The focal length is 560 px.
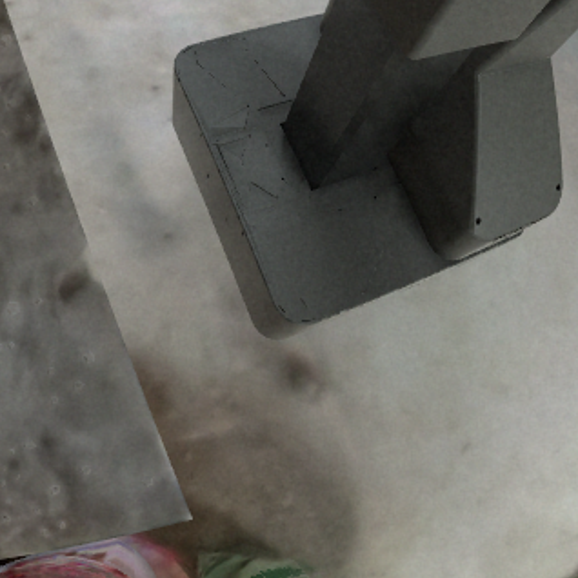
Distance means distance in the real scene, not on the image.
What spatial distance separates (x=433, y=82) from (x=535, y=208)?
30.8 cm

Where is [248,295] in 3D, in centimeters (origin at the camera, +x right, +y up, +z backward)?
(-6.9, -1.1, -93.2)

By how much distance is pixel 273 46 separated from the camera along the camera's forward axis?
891 mm

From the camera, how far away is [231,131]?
33.05 inches

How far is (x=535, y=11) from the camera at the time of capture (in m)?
0.464

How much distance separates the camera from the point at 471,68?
688mm

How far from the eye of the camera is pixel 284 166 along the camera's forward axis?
848mm

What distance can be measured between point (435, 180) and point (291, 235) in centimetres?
22.9

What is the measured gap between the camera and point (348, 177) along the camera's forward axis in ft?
2.817

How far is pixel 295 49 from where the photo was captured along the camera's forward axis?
35.36 inches

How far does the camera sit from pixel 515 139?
2.445ft

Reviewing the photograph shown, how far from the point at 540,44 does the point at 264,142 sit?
0.443m

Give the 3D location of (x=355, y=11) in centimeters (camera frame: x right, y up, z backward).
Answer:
(8.2, 28.8, -53.9)

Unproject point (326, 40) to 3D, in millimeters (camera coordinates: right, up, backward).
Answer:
(55, 292, -621)

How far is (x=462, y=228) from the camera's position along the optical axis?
30.51 inches
